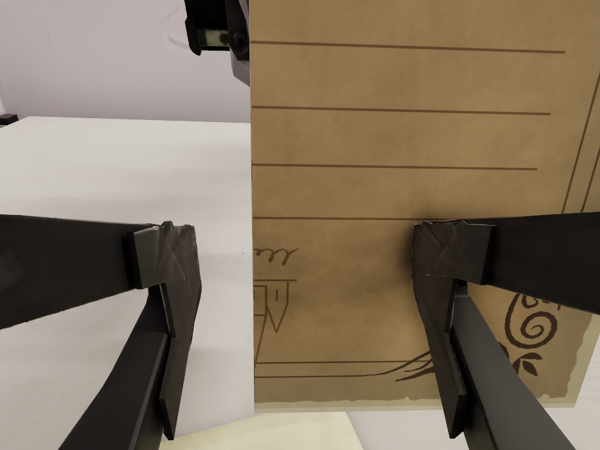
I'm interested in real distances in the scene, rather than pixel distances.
Please give distance of the point at (591, 51) from the point at (434, 159). Roughly is fine. 4 cm
Compute the depth of the point at (416, 236) in camera coordinates. Roughly is fine. 9 cm
Find the distance between the point at (432, 162) and the camera. Roughly is fine. 9 cm
What depth would a depth sensor at the camera report for the point at (591, 51)? Roughly is fine. 8 cm
Which of these is closer to the viewer: the point at (434, 159) or the point at (100, 163)? The point at (434, 159)
Could you check which is nearer to the camera, the point at (516, 369) or the point at (433, 228)? The point at (433, 228)
How far are the point at (100, 163) and the point at (432, 162) from each other? Roughly is fine. 45 cm
